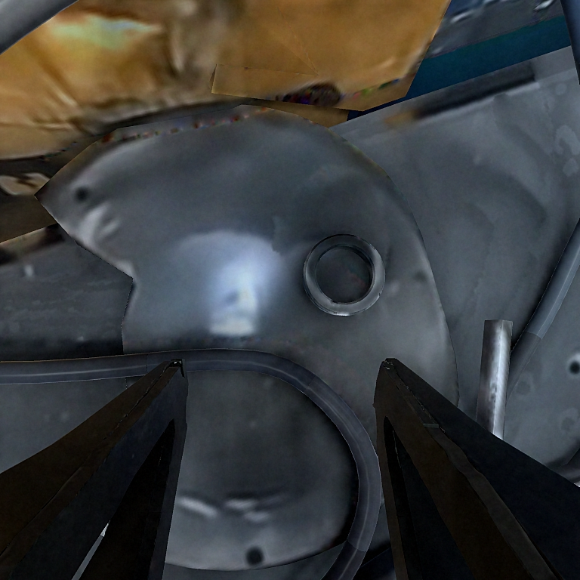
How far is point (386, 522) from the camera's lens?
16.6 centimetres

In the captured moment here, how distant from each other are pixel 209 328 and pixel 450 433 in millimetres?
106

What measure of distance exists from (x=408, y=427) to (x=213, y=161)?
0.419ft

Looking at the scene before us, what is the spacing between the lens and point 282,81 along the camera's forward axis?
0.16 meters

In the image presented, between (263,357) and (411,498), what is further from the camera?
(263,357)

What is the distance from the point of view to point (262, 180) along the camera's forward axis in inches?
6.21

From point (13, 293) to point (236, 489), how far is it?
127mm

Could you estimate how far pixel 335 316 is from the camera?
0.15 meters

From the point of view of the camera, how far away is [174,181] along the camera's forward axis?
0.511 feet

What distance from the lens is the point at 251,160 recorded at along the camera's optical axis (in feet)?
0.52

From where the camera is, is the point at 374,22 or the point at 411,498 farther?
the point at 374,22

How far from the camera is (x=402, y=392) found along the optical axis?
0.07 metres

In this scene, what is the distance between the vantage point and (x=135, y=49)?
12.2 cm

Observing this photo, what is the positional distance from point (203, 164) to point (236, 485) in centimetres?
12.5

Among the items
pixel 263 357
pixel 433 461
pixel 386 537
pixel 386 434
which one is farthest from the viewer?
pixel 386 537

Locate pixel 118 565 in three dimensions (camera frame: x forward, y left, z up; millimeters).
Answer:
(72, 32, -51)

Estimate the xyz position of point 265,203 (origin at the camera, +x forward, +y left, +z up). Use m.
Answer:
(0.157, 0.010, 0.035)
